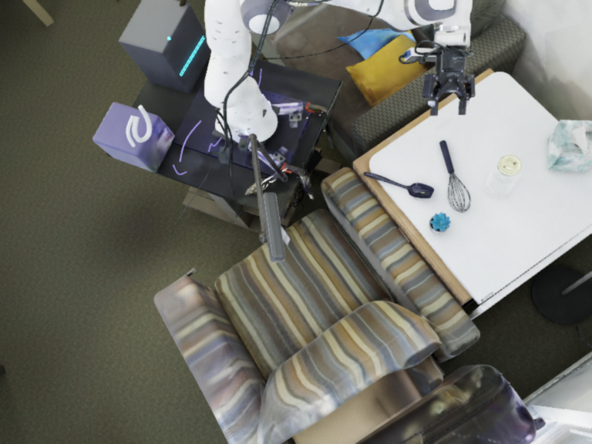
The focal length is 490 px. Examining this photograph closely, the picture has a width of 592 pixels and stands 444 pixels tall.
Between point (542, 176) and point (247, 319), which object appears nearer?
point (542, 176)

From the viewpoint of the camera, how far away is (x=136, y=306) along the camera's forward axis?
2.438 m

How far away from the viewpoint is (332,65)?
7.050ft

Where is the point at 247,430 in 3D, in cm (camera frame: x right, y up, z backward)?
(-15.4, -66.8, -157.4)

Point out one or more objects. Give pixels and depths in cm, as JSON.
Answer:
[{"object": "striped upholstery", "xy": [381, 330], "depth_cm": 152.1}, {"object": "black whisk", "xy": [447, 156], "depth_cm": 165.2}, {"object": "black spoon", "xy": [428, 193], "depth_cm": 162.7}, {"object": "jar lid", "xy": [506, 168], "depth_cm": 145.5}, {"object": "clear glass jar", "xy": [503, 186], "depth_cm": 151.1}, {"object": "computer", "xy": [167, 55], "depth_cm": 167.1}]

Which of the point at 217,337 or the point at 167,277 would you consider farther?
the point at 167,277

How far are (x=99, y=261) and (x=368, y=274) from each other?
4.818ft

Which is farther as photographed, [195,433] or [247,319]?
[195,433]

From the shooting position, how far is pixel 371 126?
5.989 feet

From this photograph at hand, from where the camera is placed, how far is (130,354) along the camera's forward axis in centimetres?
236.5

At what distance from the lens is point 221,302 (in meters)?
1.934

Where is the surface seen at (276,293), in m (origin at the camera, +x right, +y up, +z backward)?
(-0.075, -0.273, -1.882)

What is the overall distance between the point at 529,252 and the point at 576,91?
2.290 ft

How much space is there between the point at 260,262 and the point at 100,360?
3.439 ft

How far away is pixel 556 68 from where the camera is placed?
71.61 inches

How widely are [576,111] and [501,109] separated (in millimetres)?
390

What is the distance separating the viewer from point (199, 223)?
2.523 metres

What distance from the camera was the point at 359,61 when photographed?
6.991 feet
